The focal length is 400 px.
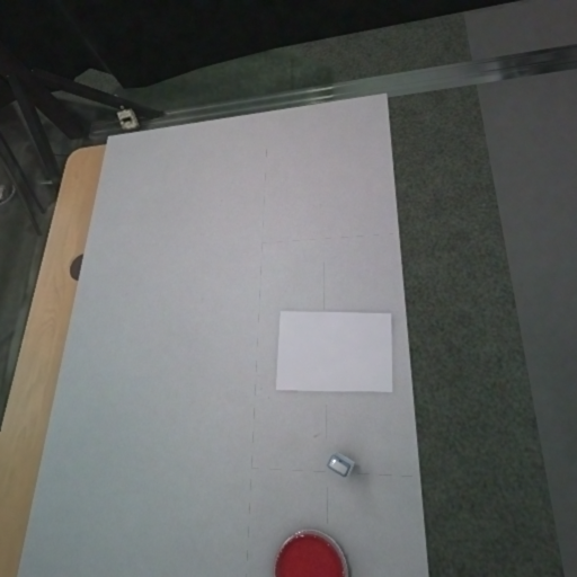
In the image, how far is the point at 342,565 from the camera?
1.377ft

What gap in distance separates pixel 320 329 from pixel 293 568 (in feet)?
0.88

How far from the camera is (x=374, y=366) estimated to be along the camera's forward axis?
0.49m

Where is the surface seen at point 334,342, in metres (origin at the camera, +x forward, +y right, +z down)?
(0.515, 0.059, 0.069)

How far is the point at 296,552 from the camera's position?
435mm

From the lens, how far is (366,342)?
50.6cm

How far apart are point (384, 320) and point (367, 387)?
0.09m

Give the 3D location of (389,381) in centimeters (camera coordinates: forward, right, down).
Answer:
(48.4, 12.2, 11.3)

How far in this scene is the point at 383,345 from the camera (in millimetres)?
500

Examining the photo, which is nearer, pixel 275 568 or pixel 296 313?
pixel 275 568

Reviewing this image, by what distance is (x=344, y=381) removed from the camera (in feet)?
1.63

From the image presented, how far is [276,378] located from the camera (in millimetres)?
515

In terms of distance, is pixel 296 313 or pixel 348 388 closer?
pixel 348 388

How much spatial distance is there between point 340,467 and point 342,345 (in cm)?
15.1

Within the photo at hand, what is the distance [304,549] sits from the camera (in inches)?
17.12

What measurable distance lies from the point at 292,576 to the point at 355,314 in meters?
0.30
